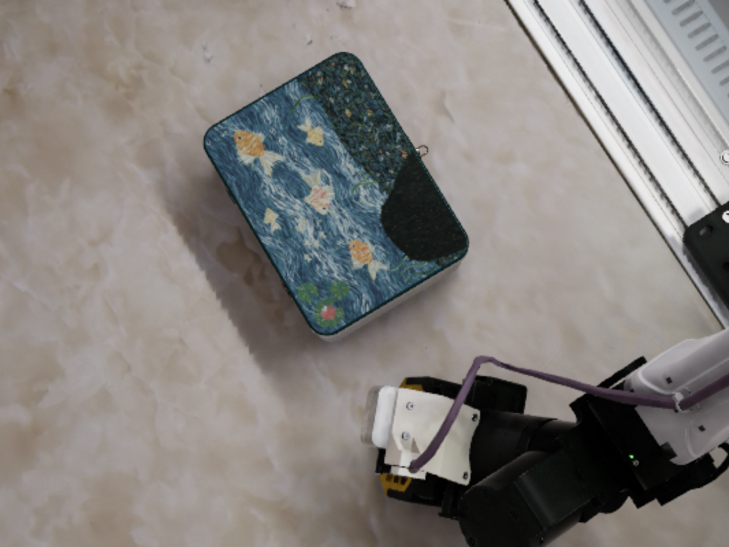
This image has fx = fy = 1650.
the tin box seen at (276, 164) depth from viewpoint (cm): 118
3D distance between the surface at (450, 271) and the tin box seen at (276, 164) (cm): 16
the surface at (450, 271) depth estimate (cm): 122
